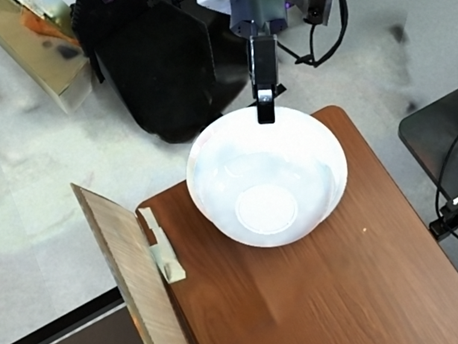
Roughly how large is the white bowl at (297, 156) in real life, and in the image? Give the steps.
True span ~ 18.1 cm
Edges: (214, 224), (318, 120)
Span in pixels = sqrt((318 - 214)**2 + (224 - 120)**2) = 147 px
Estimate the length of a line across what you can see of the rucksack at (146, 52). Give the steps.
True span ~ 27.9 cm
Edges: (111, 88), (187, 13)
Span in pixels = sqrt((187 - 111)**2 + (88 - 13)**2) = 107 px
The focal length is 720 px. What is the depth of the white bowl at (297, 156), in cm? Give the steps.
Depth = focal length * true span / span in pixels = 720 * 18.1 / 147 = 88.7 cm
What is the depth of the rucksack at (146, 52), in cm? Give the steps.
Depth = focal length * true span / span in pixels = 720 * 27.9 / 107 = 187.7 cm
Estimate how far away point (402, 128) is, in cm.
111.4
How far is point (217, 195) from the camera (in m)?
0.872
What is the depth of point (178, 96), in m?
1.858
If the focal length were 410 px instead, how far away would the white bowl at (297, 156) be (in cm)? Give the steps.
Depth = focal length * true span / span in pixels = 410 * 18.1 / 147 = 50.5 cm
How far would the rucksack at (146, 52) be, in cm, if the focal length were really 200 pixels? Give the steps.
Depth = focal length * true span / span in pixels = 200 * 27.9 / 107 = 52.1 cm
